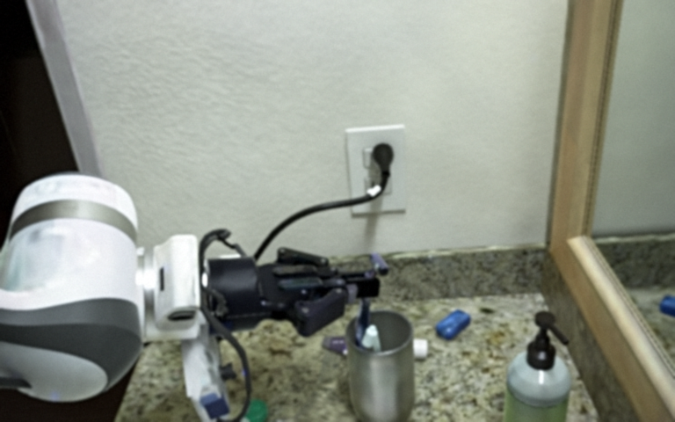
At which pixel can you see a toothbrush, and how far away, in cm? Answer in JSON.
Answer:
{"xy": [371, 334], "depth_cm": 58.6}

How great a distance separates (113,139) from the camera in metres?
0.787

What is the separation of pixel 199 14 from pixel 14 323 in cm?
43.4

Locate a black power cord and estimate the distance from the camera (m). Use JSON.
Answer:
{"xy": [386, 156], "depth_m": 0.759}

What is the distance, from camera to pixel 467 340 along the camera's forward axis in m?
0.813

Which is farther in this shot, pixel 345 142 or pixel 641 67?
pixel 345 142

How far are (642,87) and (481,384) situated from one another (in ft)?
1.247

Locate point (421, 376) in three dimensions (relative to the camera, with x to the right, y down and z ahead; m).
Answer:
(0.102, 0.202, 0.764)

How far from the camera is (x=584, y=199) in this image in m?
0.714

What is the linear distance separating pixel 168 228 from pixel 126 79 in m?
0.208

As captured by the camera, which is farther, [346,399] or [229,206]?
[229,206]

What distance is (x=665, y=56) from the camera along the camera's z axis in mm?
516

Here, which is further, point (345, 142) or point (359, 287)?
point (345, 142)

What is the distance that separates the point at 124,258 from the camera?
1.567 ft

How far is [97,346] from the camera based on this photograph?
0.423m

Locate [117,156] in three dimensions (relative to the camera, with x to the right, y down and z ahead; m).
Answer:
(-0.280, -0.070, 0.798)

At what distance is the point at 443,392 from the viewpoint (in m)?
0.739

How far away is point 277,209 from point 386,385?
288 millimetres

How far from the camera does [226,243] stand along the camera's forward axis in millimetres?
632
